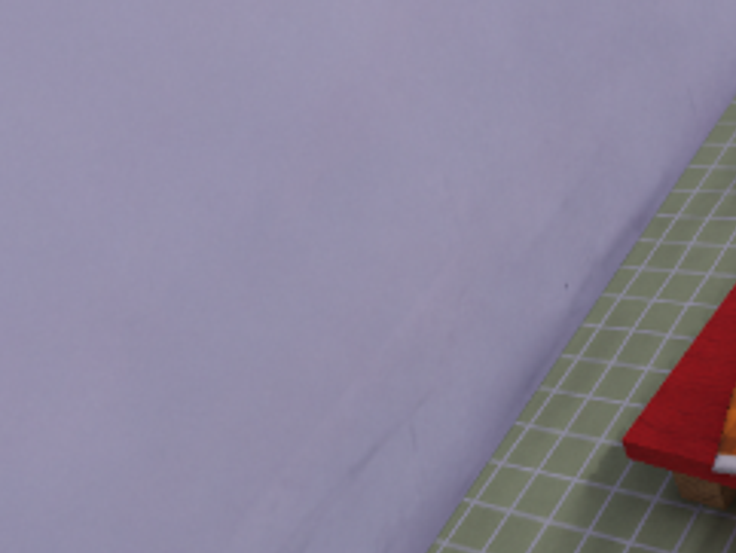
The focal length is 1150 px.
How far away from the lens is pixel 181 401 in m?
0.77

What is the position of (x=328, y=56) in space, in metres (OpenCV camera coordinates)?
(-0.029, -0.163, 0.848)

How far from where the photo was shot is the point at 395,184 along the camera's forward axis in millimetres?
914

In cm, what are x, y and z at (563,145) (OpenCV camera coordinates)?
(19.0, -12.8, 109.8)

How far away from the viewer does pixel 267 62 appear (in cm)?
80.3

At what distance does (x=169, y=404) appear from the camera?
76.0cm

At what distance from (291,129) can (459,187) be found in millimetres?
205

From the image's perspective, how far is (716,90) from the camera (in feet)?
4.43

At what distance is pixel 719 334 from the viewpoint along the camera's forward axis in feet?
2.97

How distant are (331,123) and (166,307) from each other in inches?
7.72

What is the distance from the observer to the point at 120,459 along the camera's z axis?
2.411ft

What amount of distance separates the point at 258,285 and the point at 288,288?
30mm

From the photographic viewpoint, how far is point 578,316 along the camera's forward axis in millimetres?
1139

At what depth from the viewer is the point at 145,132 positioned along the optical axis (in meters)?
0.73

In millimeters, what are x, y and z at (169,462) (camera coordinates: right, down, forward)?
(-127, 120, 764)

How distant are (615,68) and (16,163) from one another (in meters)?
0.69
